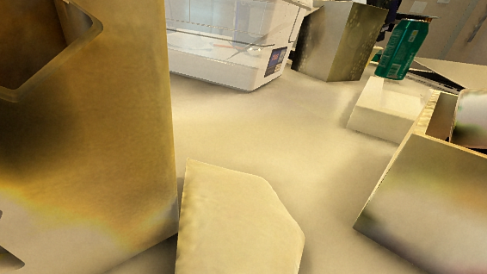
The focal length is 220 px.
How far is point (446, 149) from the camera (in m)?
0.09
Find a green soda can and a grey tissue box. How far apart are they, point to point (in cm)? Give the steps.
Green soda can: at (401, 38), depth ~ 46.5 cm
Grey tissue box: at (338, 46), depth ~ 39.7 cm
Difference in the image plane ~ 17.4 cm
Depth difference = 46.5 - 39.7 = 6.8 cm
Total distance = sqrt(difference in the image plane**2 + depth difference**2) = sqrt(17.4**2 + 6.8**2) = 18.7 cm
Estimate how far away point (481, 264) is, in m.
0.09
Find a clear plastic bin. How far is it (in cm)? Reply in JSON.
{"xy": [243, 45], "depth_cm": 27.4}
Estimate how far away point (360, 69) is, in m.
0.47
